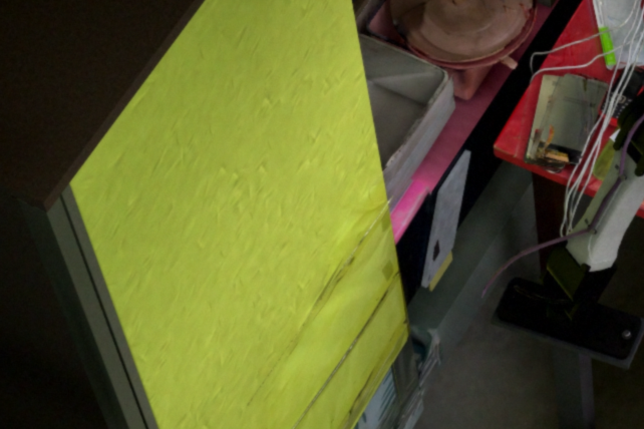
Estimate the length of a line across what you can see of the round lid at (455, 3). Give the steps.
Real size: about 22.4 cm
Edges: (390, 3), (532, 3)
Size in pixels = 532 - 390 = 142 px
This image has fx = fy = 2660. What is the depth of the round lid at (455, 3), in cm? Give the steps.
Distance = focal length * real size / size in pixels = 2660 * 22.4 / 142 = 419.6 cm
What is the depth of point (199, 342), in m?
3.434
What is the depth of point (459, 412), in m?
4.429
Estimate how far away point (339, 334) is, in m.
3.913
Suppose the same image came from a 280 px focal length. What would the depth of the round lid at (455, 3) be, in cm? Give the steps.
Distance = focal length * real size / size in pixels = 280 * 22.4 / 142 = 44.2 cm
